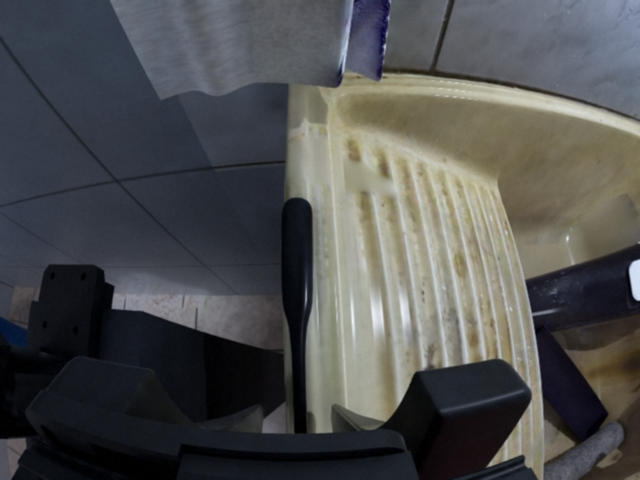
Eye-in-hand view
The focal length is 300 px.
Your fingertips get to the black handled cleaning brush at pixel [297, 251] if you move the hand 0.2 cm to the right, 6.4 cm up and 6.4 cm forward.
To line the gripper up with the spot at [73, 336], it should move 16.0 cm to the left and 1.4 cm up.
Depth-wise, along the approach, the spot at [177, 77] lies in front of the fingers by 11.7 cm.
The fingertips would draw even with the spot at [186, 397] after a forward move of 6.9 cm.
In the wrist camera frame, the gripper points at the spot at [177, 77] by going up.
